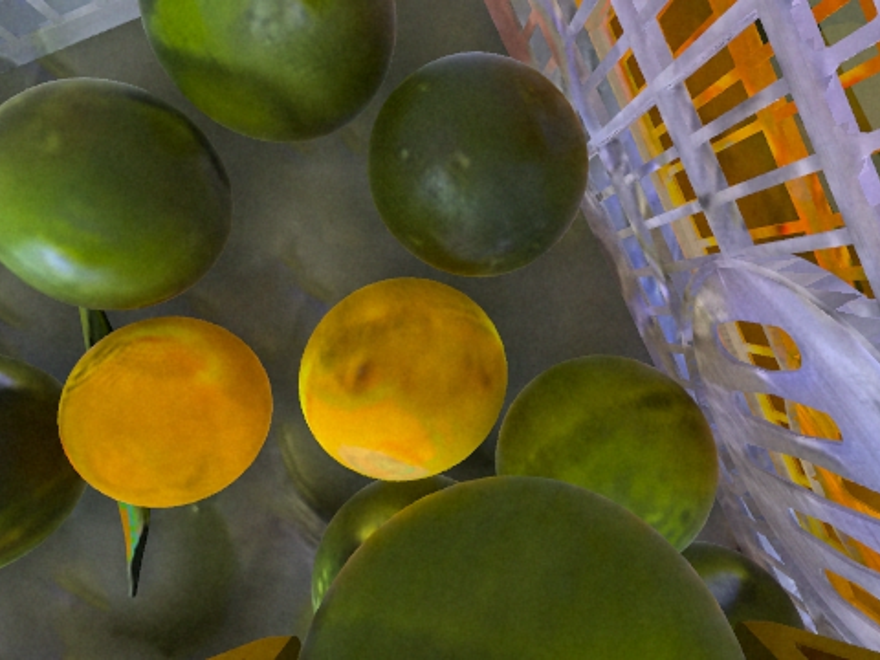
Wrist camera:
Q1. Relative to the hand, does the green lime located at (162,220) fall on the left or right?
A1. left

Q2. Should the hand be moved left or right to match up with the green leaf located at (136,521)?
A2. left

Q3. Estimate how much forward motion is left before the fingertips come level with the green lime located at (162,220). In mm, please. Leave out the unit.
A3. 66

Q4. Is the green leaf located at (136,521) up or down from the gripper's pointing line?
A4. down

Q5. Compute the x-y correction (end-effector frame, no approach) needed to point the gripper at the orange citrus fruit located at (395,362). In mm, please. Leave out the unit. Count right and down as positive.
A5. (-26, -24)

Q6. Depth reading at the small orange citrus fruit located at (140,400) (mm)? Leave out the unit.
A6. 134

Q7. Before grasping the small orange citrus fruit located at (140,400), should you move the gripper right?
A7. no

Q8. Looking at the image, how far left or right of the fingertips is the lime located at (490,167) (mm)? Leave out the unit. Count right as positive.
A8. -4

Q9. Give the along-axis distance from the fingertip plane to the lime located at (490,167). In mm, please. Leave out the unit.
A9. 69

